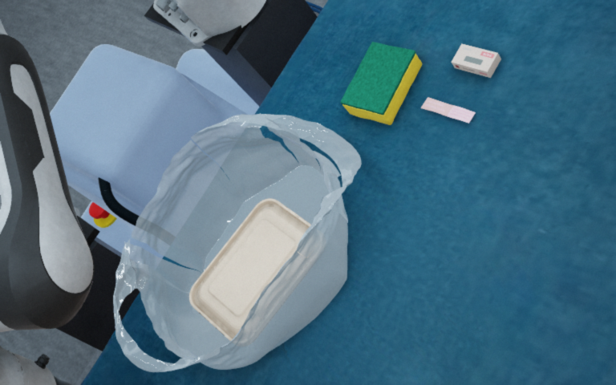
* **line length the pale pink strip at (438, 107) to the clear plastic bag at (286, 304):** 339 millimetres
* **depth at the point at (430, 69):** 1264 millimetres
* **the pale pink strip at (438, 107) depth:** 1226 millimetres
* **est. distance the point at (553, 34) to the small white box at (488, 63):** 89 millimetres
* **dist the point at (233, 55) to the point at (590, 138):** 619 millimetres
* **farther from viewpoint the point at (233, 55) vs the clear plastic bag at (286, 304):** The point at (233, 55)
